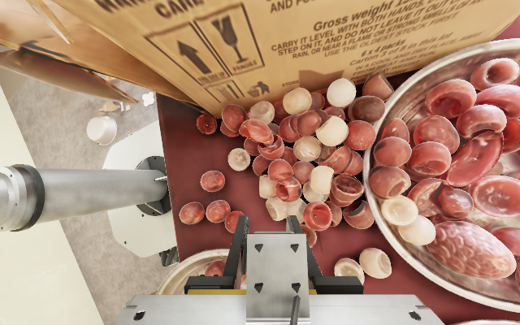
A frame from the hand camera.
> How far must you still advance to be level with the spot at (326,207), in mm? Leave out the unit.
24
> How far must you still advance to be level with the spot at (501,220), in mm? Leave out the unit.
10
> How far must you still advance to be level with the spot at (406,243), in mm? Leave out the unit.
8
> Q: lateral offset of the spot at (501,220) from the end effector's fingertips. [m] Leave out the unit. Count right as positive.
0.249
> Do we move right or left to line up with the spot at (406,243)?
right
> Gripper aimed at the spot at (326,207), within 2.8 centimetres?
No
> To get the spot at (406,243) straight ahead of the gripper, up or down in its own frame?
down
